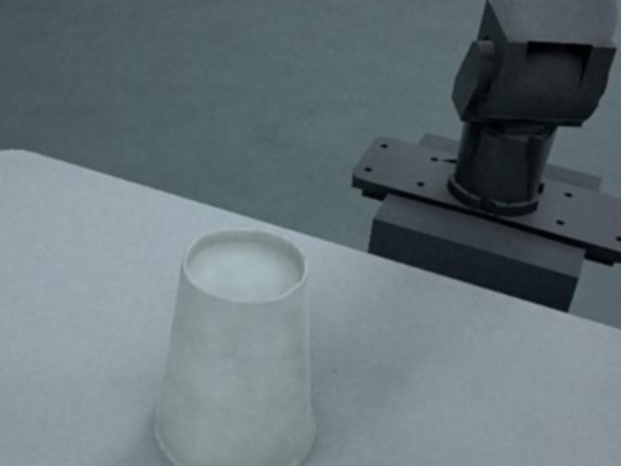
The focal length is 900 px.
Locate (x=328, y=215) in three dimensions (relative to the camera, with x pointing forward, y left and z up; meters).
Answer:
(1.900, -0.038, 0.037)

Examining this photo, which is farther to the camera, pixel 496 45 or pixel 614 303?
pixel 614 303

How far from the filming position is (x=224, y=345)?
1.216 ft

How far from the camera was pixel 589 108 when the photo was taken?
573 millimetres

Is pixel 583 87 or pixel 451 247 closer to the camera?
pixel 583 87

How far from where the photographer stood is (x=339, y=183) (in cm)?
200.9

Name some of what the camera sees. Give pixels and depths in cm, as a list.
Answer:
- white cup (235,288): 37.7 cm

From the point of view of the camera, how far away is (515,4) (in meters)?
0.536

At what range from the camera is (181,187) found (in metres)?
1.935

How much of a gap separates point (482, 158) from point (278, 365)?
0.293 metres

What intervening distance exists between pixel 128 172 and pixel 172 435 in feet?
5.270

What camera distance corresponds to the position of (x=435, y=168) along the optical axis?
682mm

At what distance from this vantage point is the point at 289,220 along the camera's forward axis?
1.870m

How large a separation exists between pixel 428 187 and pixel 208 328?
1.064 ft

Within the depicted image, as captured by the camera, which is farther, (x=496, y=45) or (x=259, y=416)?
(x=496, y=45)

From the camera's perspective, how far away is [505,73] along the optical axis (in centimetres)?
55.3

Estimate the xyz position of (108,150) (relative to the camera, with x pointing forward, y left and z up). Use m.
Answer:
(2.030, 0.460, 0.187)

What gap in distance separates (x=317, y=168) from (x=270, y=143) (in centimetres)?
14.5
